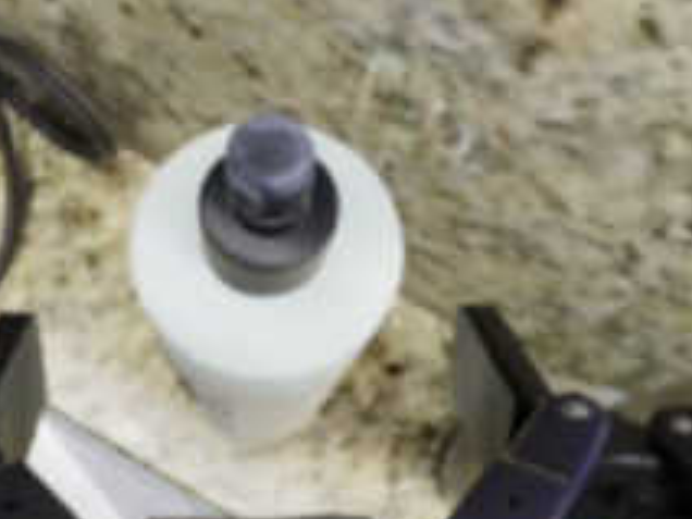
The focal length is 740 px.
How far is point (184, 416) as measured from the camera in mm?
316

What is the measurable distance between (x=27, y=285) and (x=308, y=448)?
150mm

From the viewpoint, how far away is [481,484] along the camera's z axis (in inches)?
3.59

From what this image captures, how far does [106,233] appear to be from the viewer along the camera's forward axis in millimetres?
338

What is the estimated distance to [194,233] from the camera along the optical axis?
156 millimetres

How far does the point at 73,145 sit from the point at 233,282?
0.221m

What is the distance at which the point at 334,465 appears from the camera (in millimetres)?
318

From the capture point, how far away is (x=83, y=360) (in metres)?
0.317

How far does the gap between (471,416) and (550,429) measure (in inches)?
1.43

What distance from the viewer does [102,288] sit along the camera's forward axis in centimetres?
32.9

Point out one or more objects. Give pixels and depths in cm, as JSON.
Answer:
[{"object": "white bottle", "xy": [252, 377], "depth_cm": 15.1}]

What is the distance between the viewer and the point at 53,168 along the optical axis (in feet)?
1.132

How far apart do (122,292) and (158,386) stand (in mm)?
47

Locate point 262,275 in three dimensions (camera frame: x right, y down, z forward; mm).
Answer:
(-16, 3, 139)

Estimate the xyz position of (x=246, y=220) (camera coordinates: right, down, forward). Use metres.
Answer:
(-0.018, -0.007, 0.133)
